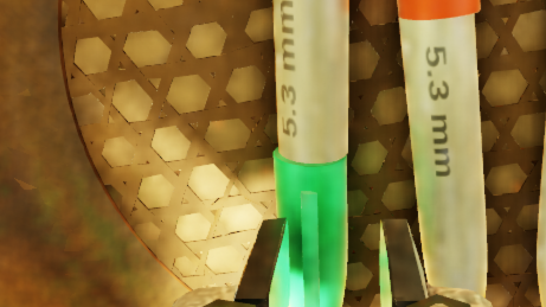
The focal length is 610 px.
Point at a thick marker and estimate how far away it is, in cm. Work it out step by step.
Pixel: (444, 42)
Endpoints: (408, 119), (479, 111)
Size in pixels = √((479 − 408)² + (119 − 111)²) = 71 px
Real size ≈ 1.7 cm
Depth = focal length × real size ÷ size in pixels = 610 × 1.7 ÷ 71 = 14.6 cm
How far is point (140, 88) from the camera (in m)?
0.156
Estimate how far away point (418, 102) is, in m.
0.143
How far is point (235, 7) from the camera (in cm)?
14.8
